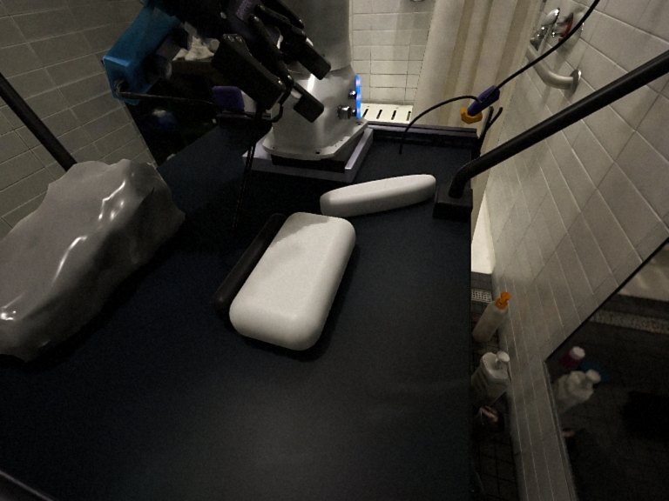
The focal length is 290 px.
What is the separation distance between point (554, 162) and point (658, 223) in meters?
0.535

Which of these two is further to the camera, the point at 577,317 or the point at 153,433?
the point at 577,317

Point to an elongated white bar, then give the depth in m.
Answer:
[392, 194], 0.423 m

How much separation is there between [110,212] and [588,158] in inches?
42.60

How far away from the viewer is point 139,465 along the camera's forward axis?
0.758 feet

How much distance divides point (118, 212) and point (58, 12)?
1431mm

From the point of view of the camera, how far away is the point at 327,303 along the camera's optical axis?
11.41 inches

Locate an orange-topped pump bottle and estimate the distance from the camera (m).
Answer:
[501,307], 1.066 m

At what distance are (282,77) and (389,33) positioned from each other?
1811 mm

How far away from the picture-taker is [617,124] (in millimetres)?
704

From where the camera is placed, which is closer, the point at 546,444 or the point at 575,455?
the point at 575,455

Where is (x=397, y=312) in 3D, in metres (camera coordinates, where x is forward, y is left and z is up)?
(0.318, -0.069, -0.068)

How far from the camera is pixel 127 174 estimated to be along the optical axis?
35.0 cm

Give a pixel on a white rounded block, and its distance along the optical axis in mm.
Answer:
(302,265), 307 mm

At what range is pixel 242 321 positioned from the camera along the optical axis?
0.274 metres

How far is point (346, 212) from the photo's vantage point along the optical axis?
16.84 inches

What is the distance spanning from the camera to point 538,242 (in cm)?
102.2

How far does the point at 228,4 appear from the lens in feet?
0.836

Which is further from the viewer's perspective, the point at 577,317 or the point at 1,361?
the point at 577,317

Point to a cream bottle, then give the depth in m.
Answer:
(493, 380), 0.900 m

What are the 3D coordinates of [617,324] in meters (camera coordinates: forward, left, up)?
(0.602, -0.582, -0.153)
